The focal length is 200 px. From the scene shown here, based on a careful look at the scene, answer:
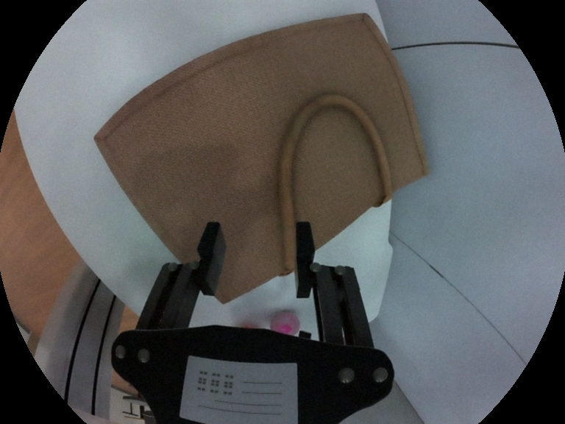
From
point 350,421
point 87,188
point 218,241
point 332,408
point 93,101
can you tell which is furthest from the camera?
point 350,421

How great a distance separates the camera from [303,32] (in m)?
0.159

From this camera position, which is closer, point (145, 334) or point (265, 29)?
point (145, 334)

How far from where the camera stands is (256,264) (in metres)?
0.227

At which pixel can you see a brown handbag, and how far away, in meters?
(353,121), 0.214 meters

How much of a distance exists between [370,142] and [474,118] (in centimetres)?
15.6

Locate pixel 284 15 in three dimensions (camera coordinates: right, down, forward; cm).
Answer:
(0.2, -24.3, 16.1)

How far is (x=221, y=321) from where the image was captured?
0.371 meters

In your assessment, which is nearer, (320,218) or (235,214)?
(235,214)

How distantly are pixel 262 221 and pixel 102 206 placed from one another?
0.755 feet

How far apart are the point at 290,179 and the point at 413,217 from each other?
11.53 inches

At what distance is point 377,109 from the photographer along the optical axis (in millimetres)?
208

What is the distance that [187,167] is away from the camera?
18.0 centimetres

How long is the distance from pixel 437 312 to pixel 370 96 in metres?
0.462

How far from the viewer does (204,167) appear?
0.614 feet

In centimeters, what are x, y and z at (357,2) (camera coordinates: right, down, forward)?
(11.4, -31.5, 16.3)

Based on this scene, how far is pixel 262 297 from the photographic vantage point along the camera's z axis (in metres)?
0.369

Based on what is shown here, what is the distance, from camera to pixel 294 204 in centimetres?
22.6
